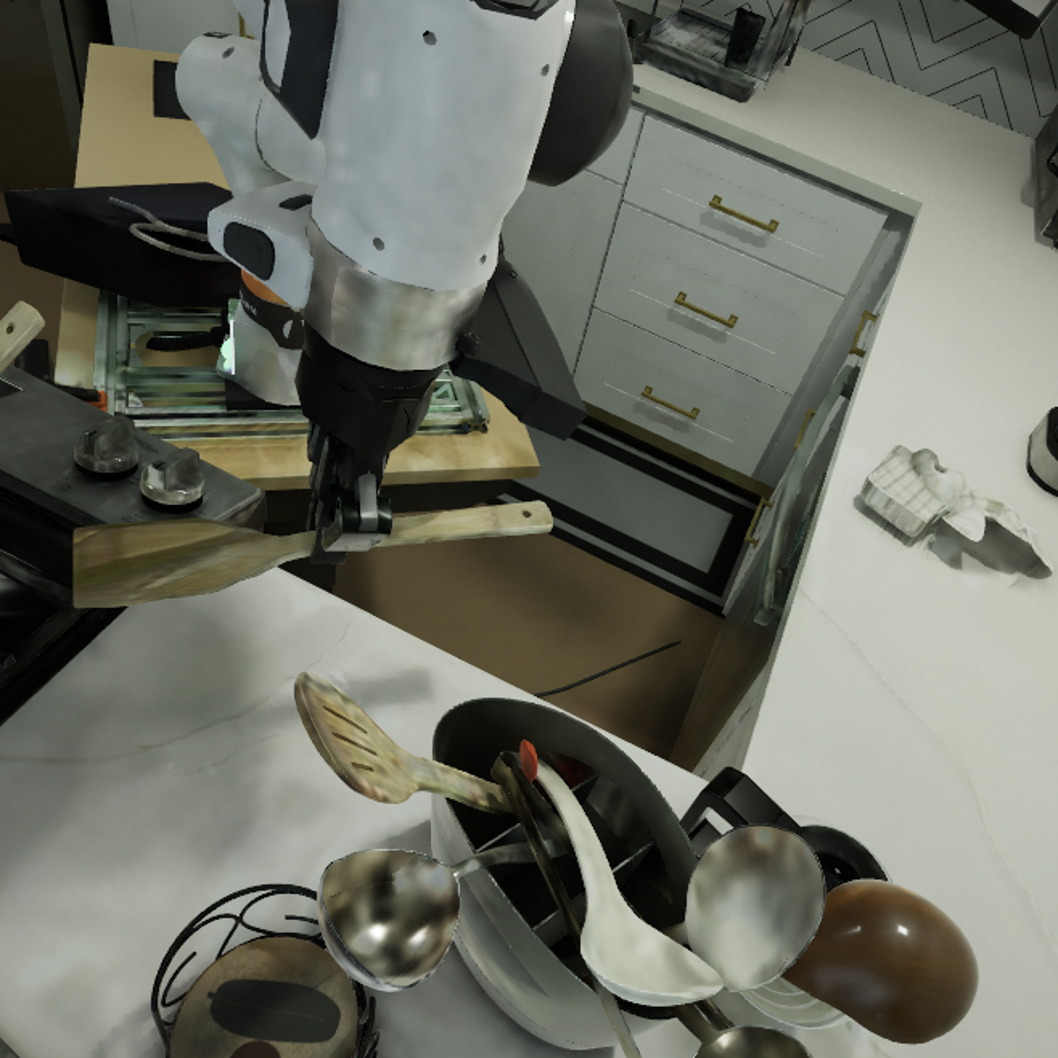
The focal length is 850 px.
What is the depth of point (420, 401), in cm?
44.9
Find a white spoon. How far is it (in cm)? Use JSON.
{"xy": [660, 959], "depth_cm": 45.4}
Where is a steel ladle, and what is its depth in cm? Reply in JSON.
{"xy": [402, 909], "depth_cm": 40.9}
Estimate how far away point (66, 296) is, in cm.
118.6
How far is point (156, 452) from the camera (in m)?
0.82
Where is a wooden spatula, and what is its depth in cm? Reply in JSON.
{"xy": [145, 565], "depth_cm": 50.8}
